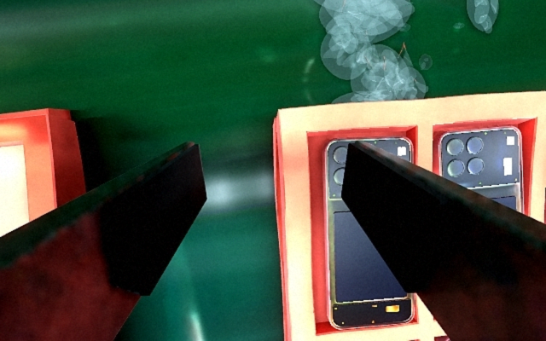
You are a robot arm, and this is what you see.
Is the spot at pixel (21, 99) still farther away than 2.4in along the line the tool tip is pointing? Yes
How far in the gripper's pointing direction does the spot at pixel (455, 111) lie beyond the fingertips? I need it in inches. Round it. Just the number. 3
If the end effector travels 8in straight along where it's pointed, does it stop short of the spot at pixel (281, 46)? No
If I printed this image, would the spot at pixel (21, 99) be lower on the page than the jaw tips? No
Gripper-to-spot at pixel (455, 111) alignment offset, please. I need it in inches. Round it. right by 6; up by 1
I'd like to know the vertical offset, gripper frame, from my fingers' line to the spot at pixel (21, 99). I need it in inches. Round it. up by 1
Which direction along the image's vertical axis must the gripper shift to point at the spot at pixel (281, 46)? up
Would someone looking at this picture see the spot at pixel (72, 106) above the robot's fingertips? Yes
